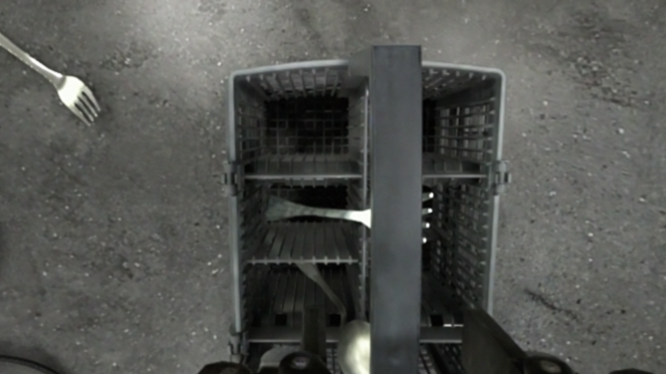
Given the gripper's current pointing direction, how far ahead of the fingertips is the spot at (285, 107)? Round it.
Roughly 20 cm ahead of the tips.
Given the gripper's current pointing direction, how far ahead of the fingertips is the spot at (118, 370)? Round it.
Roughly 20 cm ahead of the tips.
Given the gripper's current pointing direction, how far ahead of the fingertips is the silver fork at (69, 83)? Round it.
Roughly 20 cm ahead of the tips.
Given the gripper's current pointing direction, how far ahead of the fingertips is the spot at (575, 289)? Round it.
Roughly 20 cm ahead of the tips.
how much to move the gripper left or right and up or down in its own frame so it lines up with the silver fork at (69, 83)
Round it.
The gripper should go 22 cm left and 11 cm up.
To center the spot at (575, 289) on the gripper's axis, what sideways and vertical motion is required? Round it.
In the gripper frame, pointing the fingers straight at the spot at (575, 289) calls for a shift of 19 cm right and 6 cm down.
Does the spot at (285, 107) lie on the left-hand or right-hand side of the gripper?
Left, no doubt.
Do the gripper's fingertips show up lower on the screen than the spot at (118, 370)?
No.
